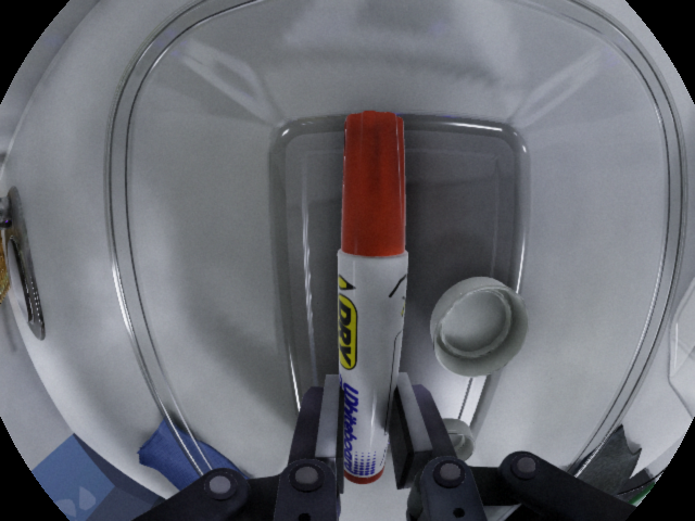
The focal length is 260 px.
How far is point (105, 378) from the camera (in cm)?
13.7
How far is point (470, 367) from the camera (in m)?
0.079
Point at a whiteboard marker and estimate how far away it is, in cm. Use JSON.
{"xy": [366, 361], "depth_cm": 6.7}
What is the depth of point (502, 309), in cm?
7.8
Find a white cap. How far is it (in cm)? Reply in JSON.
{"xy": [491, 320], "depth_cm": 7.9}
